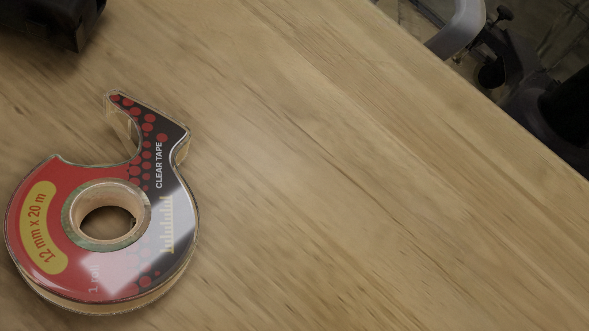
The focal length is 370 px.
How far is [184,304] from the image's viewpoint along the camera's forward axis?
5.63 inches

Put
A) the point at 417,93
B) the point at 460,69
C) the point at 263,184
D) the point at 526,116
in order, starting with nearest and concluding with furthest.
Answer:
the point at 263,184, the point at 417,93, the point at 526,116, the point at 460,69

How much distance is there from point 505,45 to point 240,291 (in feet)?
5.72

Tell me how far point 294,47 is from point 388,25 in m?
0.11

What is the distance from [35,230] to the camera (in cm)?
12.4

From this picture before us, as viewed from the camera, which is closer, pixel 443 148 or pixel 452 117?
pixel 443 148

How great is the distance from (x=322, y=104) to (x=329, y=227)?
0.08m

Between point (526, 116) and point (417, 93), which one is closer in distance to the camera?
point (417, 93)

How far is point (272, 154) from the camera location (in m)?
0.20

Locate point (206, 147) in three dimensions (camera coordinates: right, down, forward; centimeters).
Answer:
(-4.4, -0.9, 18.4)

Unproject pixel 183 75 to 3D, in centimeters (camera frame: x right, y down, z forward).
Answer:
(-6.1, -4.9, 20.2)

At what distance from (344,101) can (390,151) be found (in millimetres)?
44

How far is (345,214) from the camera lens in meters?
0.19

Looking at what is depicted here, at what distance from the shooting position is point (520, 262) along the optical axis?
0.737ft

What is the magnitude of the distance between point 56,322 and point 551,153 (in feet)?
1.15

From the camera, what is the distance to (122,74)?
0.19 meters

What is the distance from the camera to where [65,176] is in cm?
13.6

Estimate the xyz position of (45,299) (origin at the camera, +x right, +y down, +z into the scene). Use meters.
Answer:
(-0.086, 0.046, 0.128)

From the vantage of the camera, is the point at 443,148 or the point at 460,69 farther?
the point at 460,69

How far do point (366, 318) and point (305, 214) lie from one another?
0.06 metres

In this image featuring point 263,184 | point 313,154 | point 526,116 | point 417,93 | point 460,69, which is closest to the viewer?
point 263,184

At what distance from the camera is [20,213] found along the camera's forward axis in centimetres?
12.5

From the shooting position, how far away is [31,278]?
11.6 centimetres
